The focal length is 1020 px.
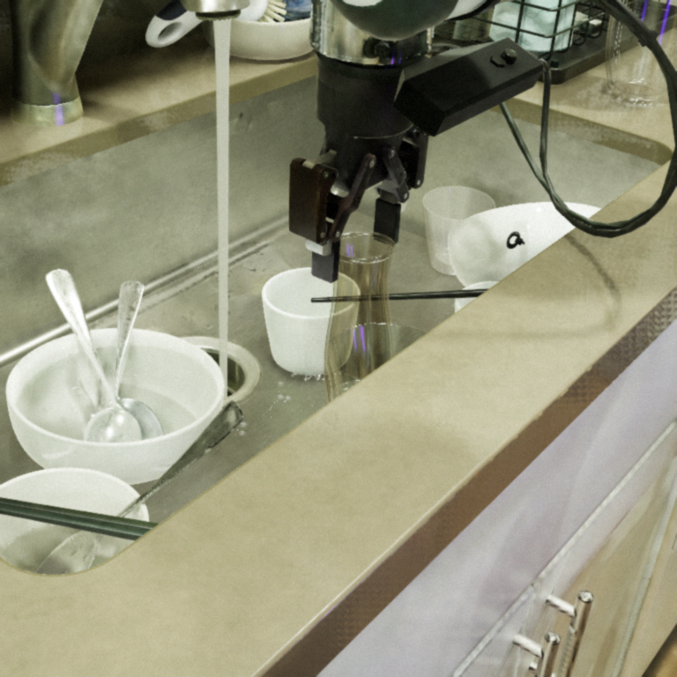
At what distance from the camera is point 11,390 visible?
0.78 metres

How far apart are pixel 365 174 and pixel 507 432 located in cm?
26.1

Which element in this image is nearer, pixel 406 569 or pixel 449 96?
pixel 406 569

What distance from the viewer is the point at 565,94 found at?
3.424 feet

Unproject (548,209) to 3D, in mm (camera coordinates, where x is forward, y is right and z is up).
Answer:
(921, 189, 116)

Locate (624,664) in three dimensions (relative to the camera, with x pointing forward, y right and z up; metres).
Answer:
(1.241, 0.346, -0.394)

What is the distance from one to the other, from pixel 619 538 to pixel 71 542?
53.8cm

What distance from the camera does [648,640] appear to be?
135.1 cm

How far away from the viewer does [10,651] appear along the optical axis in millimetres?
423

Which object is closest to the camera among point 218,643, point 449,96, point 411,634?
point 218,643

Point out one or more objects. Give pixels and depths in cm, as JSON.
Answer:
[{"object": "long utensil", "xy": [203, 442], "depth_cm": 66.0}, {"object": "dark chopsticks", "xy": [66, 522], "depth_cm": 62.9}]

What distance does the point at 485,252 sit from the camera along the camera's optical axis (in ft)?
3.09

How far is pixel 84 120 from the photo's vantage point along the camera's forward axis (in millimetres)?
906

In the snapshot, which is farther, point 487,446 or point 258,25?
point 258,25

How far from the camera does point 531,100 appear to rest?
102.2 cm

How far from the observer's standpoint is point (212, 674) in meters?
0.42

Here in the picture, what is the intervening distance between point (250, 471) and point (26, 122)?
0.50m

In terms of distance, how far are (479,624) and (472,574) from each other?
72 mm
